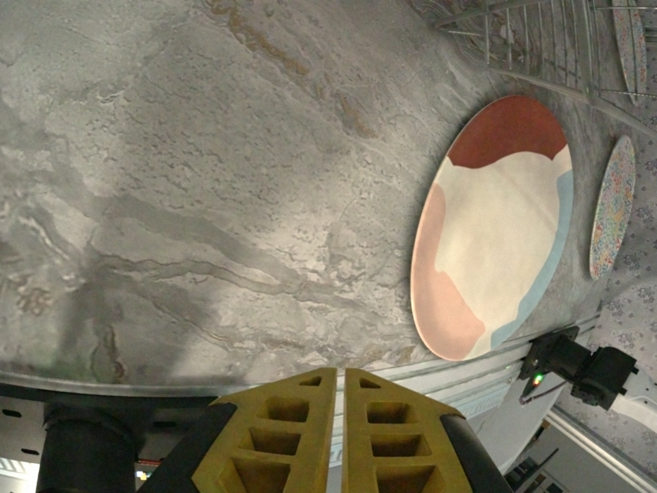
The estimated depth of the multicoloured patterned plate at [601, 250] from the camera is 418 millimeters.
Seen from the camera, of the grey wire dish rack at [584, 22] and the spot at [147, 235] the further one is the spot at [147, 235].
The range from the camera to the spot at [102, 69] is 107 millimeters.
